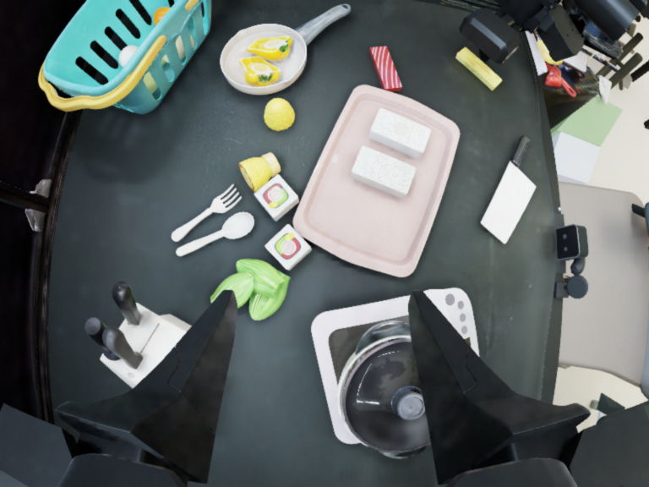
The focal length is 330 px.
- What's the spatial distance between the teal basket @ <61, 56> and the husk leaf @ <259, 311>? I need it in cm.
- 43.8 cm
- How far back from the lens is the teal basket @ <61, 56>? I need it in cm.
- 29.7 cm
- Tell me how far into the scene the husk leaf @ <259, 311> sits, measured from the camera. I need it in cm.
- 36.0 cm
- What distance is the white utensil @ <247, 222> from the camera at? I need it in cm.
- 37.8 cm
